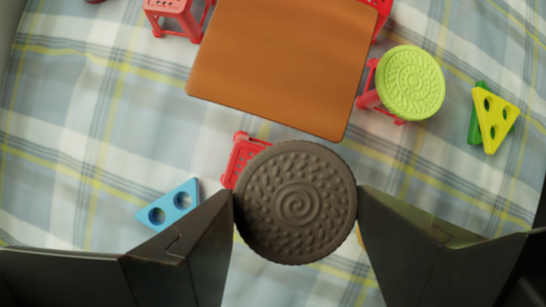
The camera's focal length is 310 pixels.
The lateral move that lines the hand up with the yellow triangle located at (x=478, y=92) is 15.0 centimeters right.
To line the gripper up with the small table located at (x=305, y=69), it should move 0.8 centimeters right and 4.4 centimeters up.
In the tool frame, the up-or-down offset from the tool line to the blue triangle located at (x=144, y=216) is 5.4 centimeters down.
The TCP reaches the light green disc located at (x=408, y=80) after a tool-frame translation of 7.0 centimeters right, 4.1 centimeters up and 6.2 centimeters forward.
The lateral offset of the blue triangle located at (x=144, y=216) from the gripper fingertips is 9.1 centimeters left.
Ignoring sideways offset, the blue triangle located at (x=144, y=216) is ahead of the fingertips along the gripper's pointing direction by 7.3 centimeters.
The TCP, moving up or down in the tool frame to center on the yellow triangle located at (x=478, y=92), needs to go 3.7 centimeters up.
